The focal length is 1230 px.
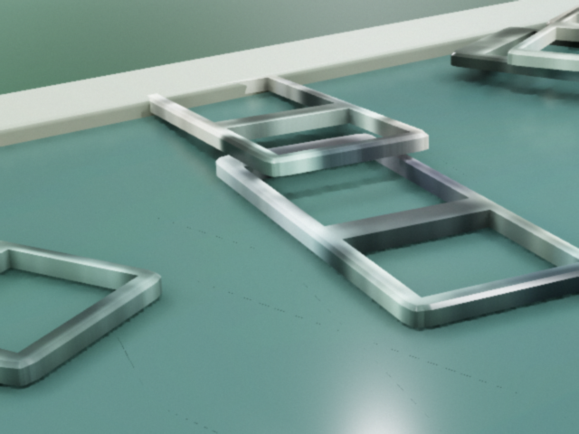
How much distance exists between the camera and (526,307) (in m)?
0.284

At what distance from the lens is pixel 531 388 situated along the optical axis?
0.249 metres

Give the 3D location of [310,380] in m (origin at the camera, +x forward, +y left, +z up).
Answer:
(0.254, -0.004, -0.034)

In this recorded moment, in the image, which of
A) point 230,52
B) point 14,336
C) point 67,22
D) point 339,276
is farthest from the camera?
point 67,22

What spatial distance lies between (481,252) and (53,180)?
13.8cm

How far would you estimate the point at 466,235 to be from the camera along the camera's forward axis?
1.070 ft

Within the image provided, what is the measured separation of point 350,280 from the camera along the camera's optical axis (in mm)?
299

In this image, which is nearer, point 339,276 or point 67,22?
point 339,276

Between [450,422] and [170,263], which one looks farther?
[170,263]

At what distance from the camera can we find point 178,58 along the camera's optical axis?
510 millimetres

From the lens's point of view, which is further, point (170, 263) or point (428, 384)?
point (170, 263)

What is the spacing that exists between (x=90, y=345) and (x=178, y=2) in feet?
1.235

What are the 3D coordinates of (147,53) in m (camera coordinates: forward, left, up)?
(0.519, 0.060, 0.069)

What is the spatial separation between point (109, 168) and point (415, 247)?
0.114m

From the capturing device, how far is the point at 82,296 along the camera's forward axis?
0.297 m

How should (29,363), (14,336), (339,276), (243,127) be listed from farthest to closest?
(243,127) → (339,276) → (14,336) → (29,363)

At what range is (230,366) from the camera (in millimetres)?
261

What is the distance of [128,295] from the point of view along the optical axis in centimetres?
28.4

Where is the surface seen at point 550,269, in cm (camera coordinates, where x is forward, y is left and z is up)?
(29.0, -6.1, -1.2)

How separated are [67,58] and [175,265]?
8.91 inches

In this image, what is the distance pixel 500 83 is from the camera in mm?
469

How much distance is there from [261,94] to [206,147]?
2.62 inches

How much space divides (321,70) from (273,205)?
0.500 feet
